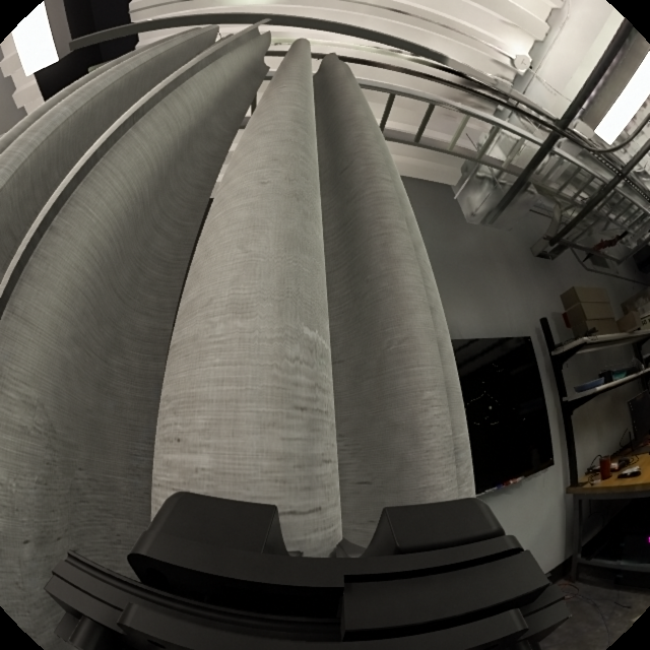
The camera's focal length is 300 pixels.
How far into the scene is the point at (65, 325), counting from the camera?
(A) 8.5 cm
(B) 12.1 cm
B
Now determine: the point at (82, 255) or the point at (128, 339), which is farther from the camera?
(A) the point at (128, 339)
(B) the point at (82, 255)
A
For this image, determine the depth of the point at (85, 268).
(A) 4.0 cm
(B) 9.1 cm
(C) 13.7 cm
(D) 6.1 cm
C
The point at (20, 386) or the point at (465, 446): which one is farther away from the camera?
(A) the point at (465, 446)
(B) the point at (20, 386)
A
